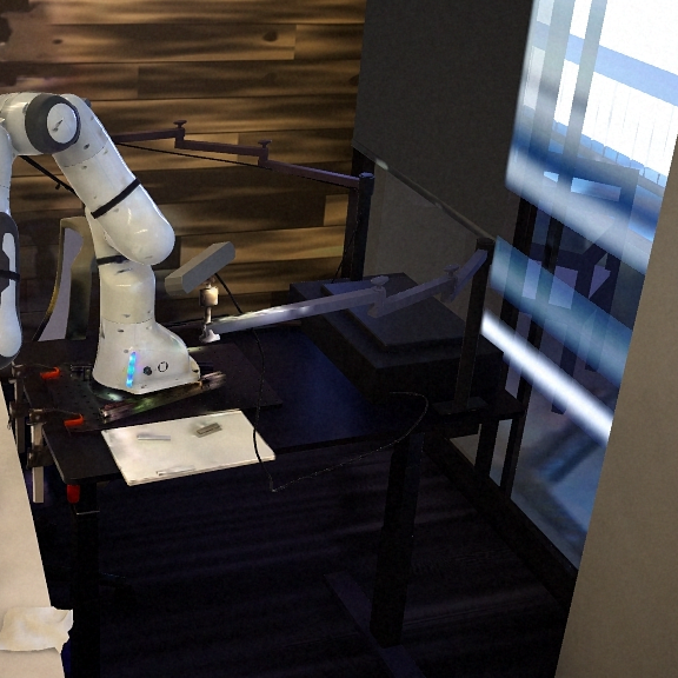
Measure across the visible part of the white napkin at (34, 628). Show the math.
True size: about 11.6 cm
Endpoints: (2, 627), (69, 630)
Size in pixels = sqrt((69 - 2)^2 + (630 - 627)^2) = 67 px
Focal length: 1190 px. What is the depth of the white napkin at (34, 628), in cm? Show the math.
Distance = focal length * true size / size in pixels = 1190 * 11.6 / 67 = 206.0 cm
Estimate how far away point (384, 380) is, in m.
2.542
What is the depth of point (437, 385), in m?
2.601
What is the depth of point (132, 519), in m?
3.682
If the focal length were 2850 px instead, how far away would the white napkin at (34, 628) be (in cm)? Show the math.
Distance = focal length * true size / size in pixels = 2850 * 11.6 / 67 = 493.4 cm
